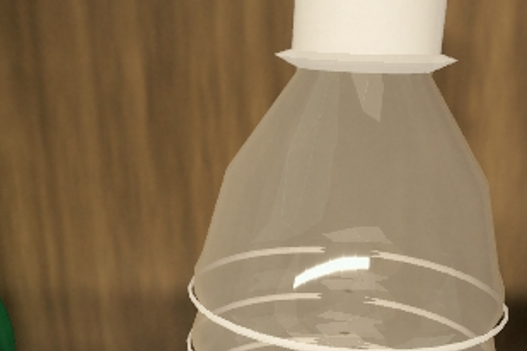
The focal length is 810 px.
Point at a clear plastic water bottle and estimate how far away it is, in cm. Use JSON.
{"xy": [384, 184], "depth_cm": 12.9}
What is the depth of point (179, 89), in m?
0.182
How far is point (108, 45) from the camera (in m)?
0.183
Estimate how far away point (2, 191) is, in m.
0.200
